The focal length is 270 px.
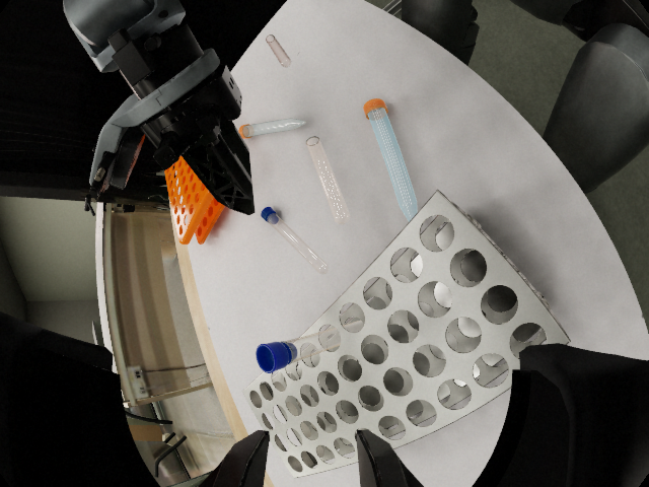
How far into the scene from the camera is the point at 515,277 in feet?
0.335

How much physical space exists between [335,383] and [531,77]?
1018mm

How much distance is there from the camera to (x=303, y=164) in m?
0.293

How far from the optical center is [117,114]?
0.389 ft

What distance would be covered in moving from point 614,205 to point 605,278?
0.740 metres

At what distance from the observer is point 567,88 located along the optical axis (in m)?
0.142

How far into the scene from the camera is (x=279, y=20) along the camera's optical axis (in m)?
0.348

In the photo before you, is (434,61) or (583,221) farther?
(434,61)

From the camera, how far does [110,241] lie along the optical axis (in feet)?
4.227

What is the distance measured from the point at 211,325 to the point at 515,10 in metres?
1.364

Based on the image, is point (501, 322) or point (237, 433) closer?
point (501, 322)

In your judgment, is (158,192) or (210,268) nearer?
(210,268)

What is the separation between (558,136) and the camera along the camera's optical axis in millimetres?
183

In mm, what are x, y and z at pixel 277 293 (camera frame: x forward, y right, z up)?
(311, -55, -58)

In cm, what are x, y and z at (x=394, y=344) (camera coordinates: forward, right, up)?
(13.9, 3.8, -5.5)

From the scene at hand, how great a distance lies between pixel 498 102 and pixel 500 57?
87.3cm

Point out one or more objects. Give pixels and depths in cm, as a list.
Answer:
- silver metal tube rack [371,373]: 14.7 cm
- blue capped clear tube [317,263]: 25.9 cm
- open clear tube [340,205]: 24.3 cm
- orange capped blue tube [403,176]: 20.3 cm

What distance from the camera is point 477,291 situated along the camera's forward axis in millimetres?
114
